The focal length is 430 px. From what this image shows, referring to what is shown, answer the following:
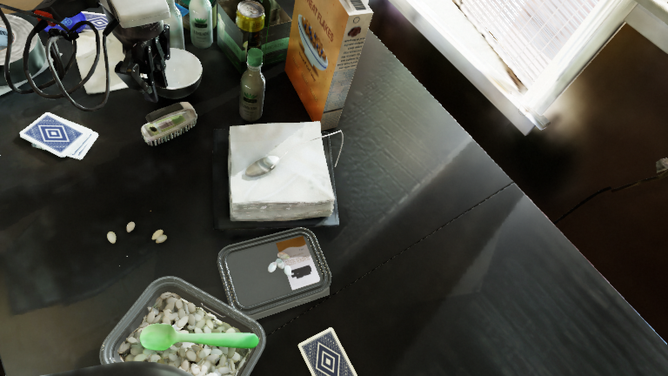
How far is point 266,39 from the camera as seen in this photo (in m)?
0.928

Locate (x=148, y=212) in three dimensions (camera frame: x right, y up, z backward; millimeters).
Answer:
(-320, -43, -737)

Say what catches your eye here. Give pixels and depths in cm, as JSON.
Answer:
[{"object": "bottle", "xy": [254, 97], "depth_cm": 83.1}, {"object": "orange carton", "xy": [316, 27], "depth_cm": 79.8}, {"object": "yellow can", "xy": [250, 18], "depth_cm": 85.5}, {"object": "white block", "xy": [297, 177], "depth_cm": 73.6}, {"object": "green spoon", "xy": [161, 335], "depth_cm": 59.0}]

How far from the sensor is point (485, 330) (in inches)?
29.68

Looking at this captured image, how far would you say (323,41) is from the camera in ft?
2.570

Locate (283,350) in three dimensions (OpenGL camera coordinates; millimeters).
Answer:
(-79, -251, -663)

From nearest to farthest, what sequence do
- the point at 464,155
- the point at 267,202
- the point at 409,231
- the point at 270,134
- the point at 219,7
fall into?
the point at 267,202 < the point at 270,134 < the point at 409,231 < the point at 219,7 < the point at 464,155

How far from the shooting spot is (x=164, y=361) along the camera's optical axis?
587 millimetres

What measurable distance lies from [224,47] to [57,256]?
55.2 cm

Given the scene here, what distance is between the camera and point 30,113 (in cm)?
79.2

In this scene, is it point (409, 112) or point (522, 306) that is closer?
point (522, 306)

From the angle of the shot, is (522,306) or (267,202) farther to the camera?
(522,306)

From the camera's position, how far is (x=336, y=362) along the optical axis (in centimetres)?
66.8

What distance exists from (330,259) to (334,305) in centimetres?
8.2

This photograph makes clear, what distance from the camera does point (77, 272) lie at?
65.9 centimetres

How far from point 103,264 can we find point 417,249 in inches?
21.20

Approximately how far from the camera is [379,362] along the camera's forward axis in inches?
26.94

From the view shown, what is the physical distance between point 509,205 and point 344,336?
1.551ft
